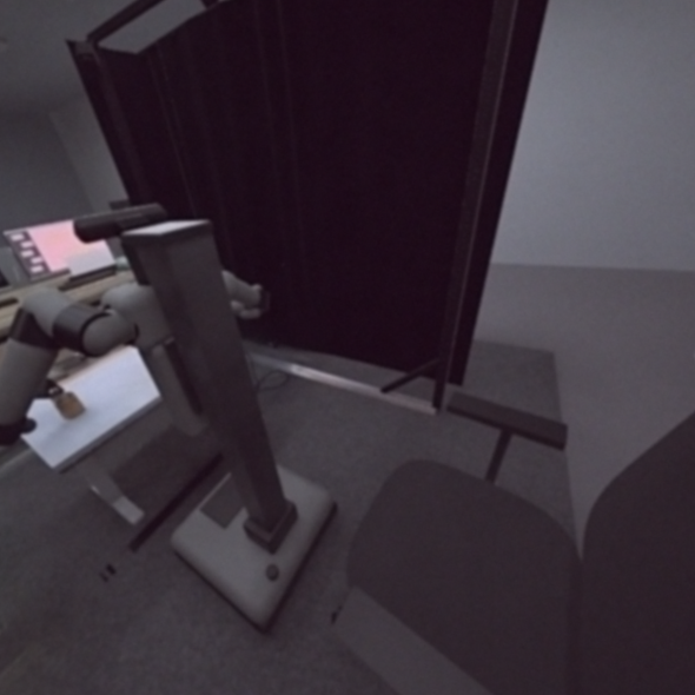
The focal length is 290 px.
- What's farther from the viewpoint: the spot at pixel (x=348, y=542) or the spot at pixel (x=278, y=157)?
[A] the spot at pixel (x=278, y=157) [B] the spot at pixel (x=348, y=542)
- A
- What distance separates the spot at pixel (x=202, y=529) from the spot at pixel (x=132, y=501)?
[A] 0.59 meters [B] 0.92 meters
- A
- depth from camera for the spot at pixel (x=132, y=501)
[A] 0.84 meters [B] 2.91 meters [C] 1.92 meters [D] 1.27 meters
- D
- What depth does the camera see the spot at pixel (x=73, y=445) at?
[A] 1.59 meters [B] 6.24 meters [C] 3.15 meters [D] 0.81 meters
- D
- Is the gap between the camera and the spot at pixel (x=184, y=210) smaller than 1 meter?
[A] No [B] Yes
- A
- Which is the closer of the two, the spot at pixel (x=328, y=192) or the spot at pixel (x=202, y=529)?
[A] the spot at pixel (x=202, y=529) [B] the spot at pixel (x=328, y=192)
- A
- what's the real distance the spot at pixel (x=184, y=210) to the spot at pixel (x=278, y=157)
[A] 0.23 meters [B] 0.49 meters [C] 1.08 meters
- C
